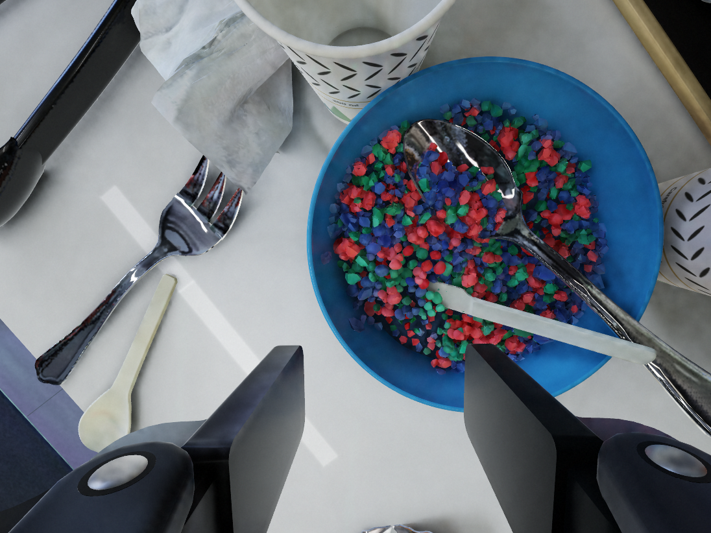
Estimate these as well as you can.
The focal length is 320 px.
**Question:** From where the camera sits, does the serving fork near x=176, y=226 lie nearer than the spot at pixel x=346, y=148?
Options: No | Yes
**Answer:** No

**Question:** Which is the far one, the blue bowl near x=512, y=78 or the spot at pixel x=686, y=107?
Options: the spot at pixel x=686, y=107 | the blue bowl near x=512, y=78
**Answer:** the spot at pixel x=686, y=107

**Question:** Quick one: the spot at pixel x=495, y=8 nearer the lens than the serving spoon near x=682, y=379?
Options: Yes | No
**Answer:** No

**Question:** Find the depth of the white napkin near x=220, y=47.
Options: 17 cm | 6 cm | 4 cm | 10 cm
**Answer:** 17 cm

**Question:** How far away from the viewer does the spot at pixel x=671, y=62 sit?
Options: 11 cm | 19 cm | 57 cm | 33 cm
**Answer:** 19 cm

